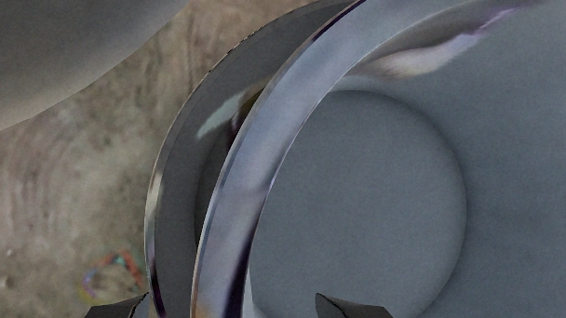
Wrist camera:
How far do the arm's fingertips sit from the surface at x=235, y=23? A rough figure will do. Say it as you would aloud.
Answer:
eighteen centimetres
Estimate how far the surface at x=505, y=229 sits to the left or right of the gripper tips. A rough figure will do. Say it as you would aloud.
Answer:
right: fifteen centimetres
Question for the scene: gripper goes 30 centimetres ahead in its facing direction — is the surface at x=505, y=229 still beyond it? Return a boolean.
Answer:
false
